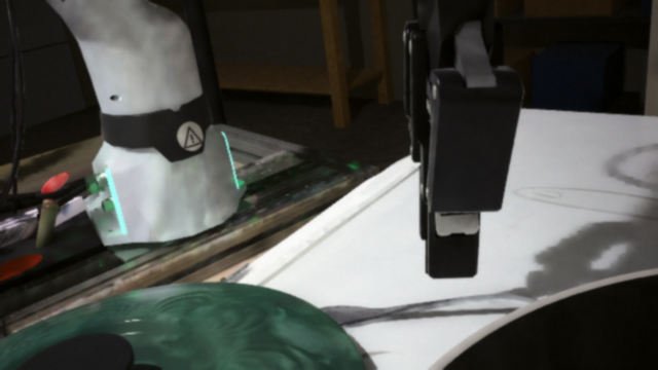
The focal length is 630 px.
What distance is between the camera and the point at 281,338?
0.287 metres

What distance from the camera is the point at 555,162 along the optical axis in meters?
0.486

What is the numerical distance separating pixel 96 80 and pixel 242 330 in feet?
1.438

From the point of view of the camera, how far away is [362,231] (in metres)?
0.422

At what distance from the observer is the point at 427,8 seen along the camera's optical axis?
0.239 metres

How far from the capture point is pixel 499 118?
0.657 feet

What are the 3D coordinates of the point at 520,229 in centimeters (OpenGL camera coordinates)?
(12.2, -2.8, -39.7)

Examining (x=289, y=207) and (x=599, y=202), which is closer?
(x=599, y=202)

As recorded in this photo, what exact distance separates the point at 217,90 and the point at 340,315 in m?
0.838

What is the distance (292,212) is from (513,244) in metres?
0.399

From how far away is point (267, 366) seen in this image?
26.5 cm

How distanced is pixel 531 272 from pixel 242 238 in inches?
16.37

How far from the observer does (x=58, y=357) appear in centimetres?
26.6

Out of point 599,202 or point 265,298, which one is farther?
point 599,202

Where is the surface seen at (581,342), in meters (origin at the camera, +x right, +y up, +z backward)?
(0.067, -0.042, -0.165)

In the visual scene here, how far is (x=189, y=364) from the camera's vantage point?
0.926 ft

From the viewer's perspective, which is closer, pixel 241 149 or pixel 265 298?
pixel 265 298
